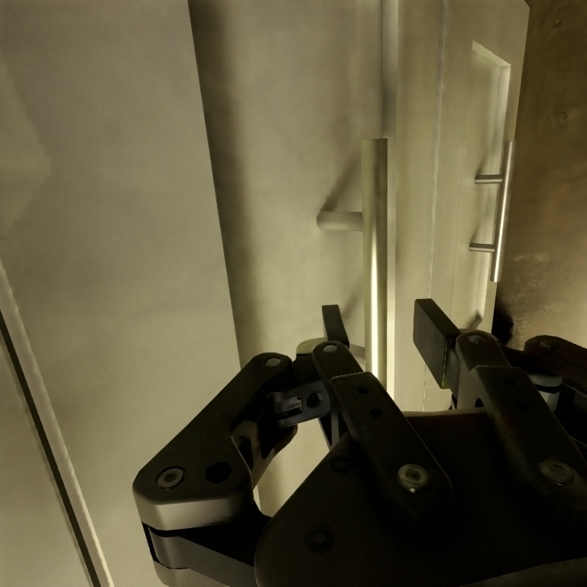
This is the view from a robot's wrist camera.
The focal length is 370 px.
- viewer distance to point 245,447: 100mm.
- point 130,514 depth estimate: 128mm.
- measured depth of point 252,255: 168mm.
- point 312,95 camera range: 183mm.
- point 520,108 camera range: 575mm.
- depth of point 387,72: 229mm.
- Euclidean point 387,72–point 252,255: 154mm.
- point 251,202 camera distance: 162mm.
